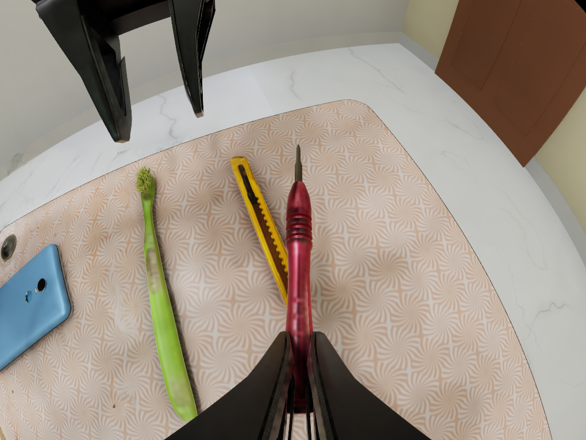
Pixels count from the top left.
Camera distance of the dark dome cap seen at <10, 244>? Answer in cm.
17.8
Please report the distance between the lens and the blue slab seen at <14, 315>. Answer in cm.
14.0
camera to the red screwdriver seen at <299, 255> distance pls
Answer in cm.
10.5
